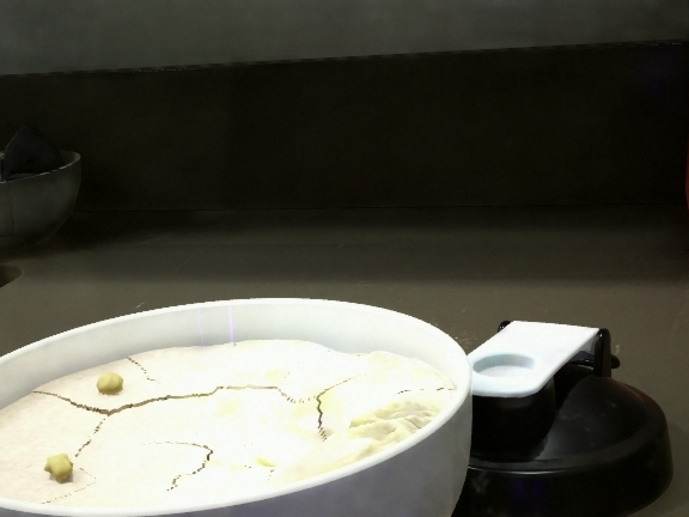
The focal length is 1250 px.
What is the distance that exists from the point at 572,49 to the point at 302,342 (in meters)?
0.418

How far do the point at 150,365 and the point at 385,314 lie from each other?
85mm

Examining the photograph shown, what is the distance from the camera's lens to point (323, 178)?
2.866ft

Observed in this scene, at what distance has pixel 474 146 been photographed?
83.6 cm

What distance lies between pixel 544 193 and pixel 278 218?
182 mm

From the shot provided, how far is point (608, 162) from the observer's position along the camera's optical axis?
813 mm

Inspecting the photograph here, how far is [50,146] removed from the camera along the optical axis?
877 mm

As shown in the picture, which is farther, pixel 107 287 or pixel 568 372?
pixel 107 287

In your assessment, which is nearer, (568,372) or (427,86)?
(568,372)

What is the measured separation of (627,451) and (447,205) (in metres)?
0.445

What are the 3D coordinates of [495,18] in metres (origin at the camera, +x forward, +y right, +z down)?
(0.827, 0.100, -0.158)

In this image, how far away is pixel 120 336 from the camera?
17.64 inches

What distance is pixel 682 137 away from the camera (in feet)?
2.606

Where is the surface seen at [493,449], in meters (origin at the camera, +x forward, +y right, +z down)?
(0.419, 0.050, 0.064)

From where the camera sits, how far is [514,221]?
2.625 ft

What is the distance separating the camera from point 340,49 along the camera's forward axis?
2.835 feet
